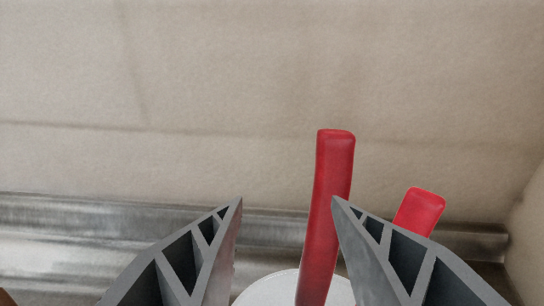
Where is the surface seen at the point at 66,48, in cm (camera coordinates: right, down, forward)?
(-14.3, -7.3, 24.6)

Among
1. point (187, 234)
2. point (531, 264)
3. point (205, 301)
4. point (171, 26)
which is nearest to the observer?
point (205, 301)

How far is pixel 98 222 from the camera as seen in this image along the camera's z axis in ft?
1.08

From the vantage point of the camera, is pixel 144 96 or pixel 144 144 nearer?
pixel 144 96

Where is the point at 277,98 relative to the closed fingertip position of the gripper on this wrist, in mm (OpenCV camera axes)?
(-1, -55, 147)

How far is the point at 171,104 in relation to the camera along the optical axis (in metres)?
0.27

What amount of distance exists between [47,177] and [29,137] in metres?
0.04

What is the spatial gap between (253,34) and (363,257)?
0.18 meters

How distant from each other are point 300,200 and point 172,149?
0.12 metres

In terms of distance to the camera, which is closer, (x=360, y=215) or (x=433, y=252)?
(x=433, y=252)

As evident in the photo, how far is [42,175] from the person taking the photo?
32.2cm

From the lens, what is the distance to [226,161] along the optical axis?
297mm

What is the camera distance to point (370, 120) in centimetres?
26.4

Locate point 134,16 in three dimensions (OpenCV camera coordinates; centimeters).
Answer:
(-8.9, -8.8, 23.0)

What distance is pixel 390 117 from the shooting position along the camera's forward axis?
26.1 centimetres

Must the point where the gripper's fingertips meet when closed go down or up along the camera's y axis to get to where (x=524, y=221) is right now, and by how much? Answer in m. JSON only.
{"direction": "down", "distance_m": 0.041}

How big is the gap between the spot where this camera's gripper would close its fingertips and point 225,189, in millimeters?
212

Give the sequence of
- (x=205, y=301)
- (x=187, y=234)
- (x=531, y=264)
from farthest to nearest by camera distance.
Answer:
(x=531, y=264) → (x=187, y=234) → (x=205, y=301)

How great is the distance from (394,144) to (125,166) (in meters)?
0.23

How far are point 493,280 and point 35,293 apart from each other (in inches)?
15.21

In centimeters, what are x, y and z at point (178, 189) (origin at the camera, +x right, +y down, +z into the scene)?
(-8.4, 3.4, 32.1)

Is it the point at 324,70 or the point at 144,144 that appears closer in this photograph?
the point at 324,70

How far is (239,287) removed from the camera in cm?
30.6

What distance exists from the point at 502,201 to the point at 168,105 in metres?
0.29

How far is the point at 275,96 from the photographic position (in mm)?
257

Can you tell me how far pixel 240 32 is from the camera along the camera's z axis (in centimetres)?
23.1

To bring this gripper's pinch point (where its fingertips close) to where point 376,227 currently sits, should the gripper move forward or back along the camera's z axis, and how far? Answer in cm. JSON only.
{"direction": "back", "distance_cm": 2.0}
